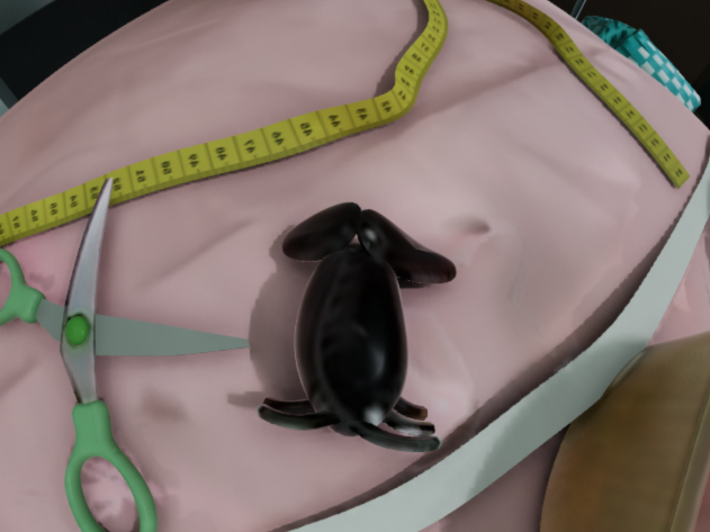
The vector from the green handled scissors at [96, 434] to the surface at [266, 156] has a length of 10.2 cm.
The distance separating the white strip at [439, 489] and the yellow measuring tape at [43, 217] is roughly 15.9 cm.
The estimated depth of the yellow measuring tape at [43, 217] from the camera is 9.8 cm.
